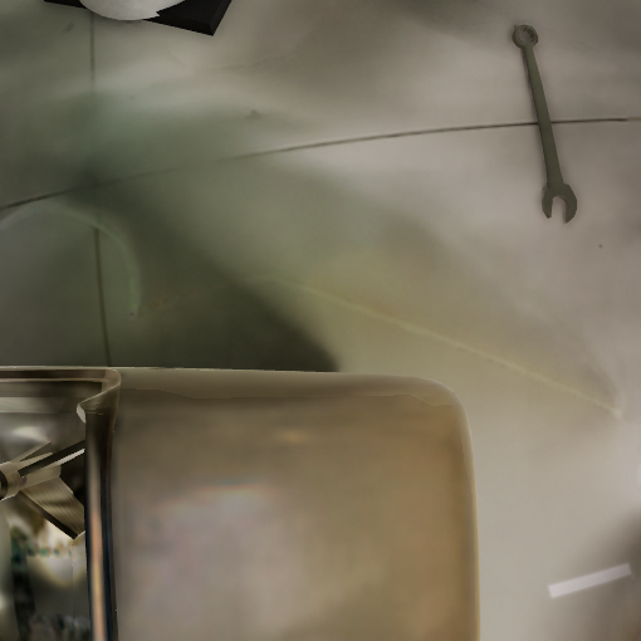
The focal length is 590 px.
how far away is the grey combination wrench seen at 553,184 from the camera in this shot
41.9 cm, roughly.
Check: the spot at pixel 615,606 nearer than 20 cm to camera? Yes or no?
no
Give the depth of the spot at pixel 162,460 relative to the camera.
Its depth is about 9.2 cm.
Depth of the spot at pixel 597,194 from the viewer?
The camera is 42.5 cm from the spot at pixel 597,194.
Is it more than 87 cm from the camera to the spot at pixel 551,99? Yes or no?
no
